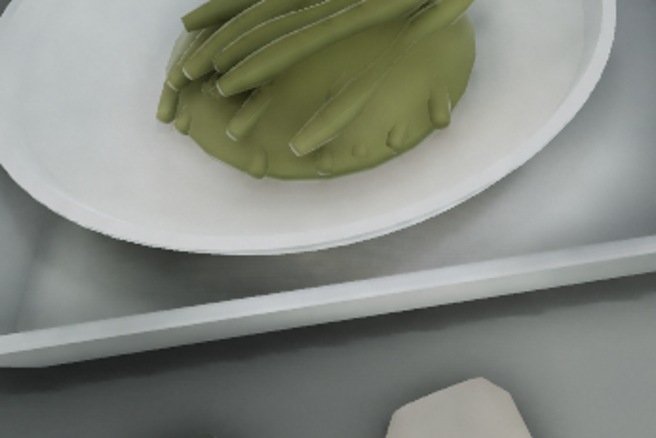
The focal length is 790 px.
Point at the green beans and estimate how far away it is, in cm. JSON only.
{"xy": [322, 101], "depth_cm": 18.0}
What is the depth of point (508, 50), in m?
0.205
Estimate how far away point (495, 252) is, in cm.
16.8
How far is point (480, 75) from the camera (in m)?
0.202
